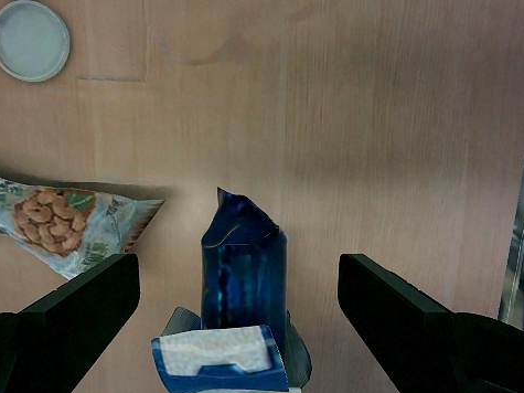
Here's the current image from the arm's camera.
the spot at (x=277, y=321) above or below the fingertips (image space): below
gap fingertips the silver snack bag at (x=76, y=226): 6.9 in
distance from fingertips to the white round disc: 12.0 in
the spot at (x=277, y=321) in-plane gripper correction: right: 0.7 in / down: 1.1 in
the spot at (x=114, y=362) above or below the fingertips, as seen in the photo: below
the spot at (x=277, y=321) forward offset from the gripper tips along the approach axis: 0.4 in
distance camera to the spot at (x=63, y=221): 7.6 in
